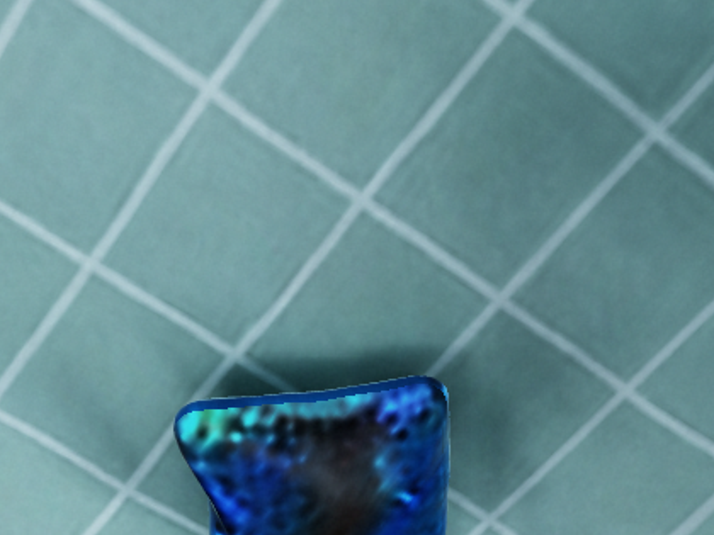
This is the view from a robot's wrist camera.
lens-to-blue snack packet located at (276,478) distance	16.5 centimetres.
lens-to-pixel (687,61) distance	15.7 centimetres.
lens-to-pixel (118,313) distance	17.5 centimetres.
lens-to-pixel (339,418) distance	16.3 centimetres.
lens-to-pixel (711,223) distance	17.1 centimetres.
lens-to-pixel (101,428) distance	18.7 centimetres.
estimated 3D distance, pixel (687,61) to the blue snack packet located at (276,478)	11.9 centimetres.
